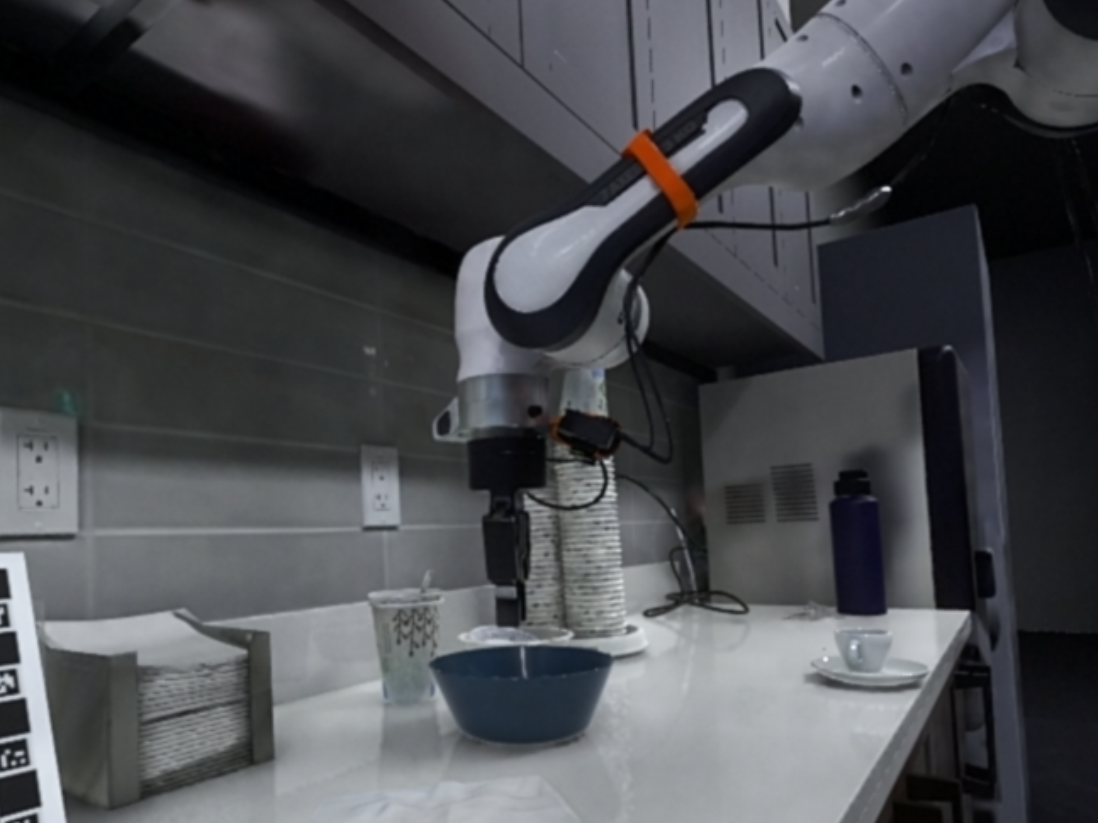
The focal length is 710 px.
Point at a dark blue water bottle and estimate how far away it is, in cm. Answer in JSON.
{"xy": [854, 550], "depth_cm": 140.6}
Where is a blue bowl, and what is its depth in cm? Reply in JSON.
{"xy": [486, 703], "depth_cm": 61.3}
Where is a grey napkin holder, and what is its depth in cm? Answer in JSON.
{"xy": [97, 701], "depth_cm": 52.5}
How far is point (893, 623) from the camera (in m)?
1.29
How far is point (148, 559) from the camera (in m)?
0.74
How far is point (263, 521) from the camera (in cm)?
85.4
